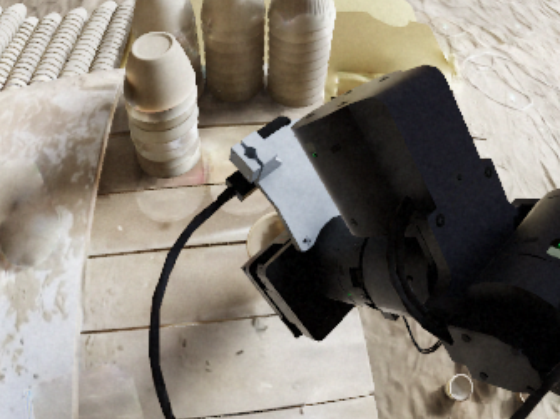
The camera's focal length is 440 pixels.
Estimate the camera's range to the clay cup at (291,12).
0.404 m

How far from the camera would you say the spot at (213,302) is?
0.397 m

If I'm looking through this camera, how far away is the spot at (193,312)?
0.392 m

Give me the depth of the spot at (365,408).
0.354 m

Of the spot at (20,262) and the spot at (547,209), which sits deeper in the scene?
The spot at (20,262)

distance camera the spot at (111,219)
0.434 m

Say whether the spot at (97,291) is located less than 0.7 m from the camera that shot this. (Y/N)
Y

